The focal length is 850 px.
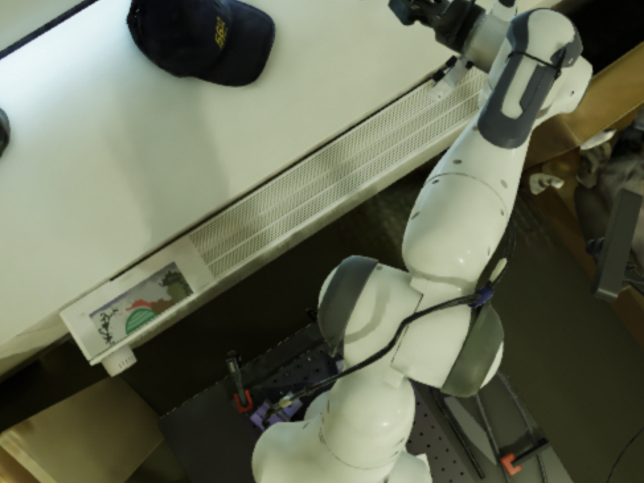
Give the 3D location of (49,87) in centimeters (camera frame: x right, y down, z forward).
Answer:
(-50.3, -28.4, 158.3)

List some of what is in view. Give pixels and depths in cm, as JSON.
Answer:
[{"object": "dark navy cap", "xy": [187, 45], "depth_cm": 150.8}]

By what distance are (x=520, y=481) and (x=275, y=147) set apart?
775 millimetres

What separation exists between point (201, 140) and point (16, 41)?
37.0 centimetres

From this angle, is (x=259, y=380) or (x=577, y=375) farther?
(x=577, y=375)

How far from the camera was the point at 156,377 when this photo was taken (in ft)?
7.717

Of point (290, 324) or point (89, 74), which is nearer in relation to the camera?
point (89, 74)

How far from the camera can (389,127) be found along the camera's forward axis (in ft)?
5.728

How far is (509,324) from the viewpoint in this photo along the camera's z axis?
7.690 ft

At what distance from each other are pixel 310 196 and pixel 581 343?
1025 millimetres

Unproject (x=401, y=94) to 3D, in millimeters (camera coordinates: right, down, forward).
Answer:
(167, -309, 1777)

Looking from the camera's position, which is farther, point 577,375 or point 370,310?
point 577,375

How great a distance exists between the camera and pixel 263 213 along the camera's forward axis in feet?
5.717

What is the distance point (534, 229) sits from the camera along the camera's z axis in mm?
2348

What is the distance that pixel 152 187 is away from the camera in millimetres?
1577

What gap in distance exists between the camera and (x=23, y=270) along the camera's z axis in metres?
1.577

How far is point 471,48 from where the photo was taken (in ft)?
3.990

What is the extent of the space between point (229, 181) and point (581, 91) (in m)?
0.674
